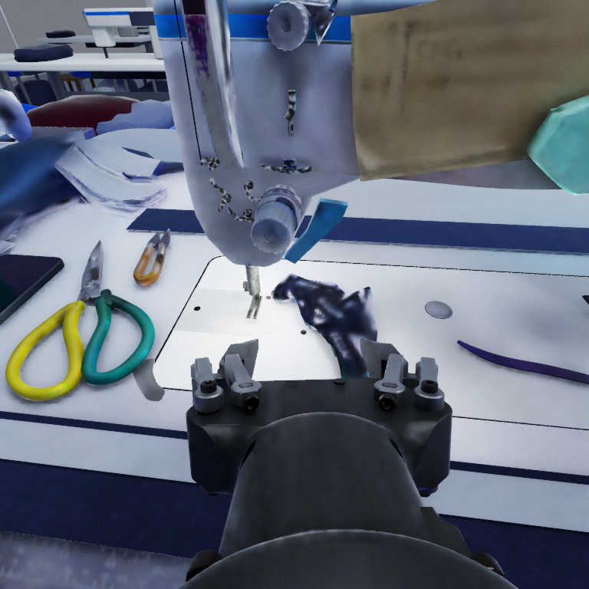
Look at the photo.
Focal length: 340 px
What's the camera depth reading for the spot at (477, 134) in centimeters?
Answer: That's 15.5 cm.
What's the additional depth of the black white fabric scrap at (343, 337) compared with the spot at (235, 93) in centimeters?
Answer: 9.9 cm.
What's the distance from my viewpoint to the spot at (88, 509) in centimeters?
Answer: 18.5 cm from the camera.
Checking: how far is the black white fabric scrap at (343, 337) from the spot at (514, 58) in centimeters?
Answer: Straight line: 18.9 cm.
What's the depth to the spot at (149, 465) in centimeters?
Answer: The camera is 20.3 cm from the spot at (149, 465).
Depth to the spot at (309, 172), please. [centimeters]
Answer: That's 18.6 cm.
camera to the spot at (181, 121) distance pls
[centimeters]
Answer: Somewhere near 18.1 cm.
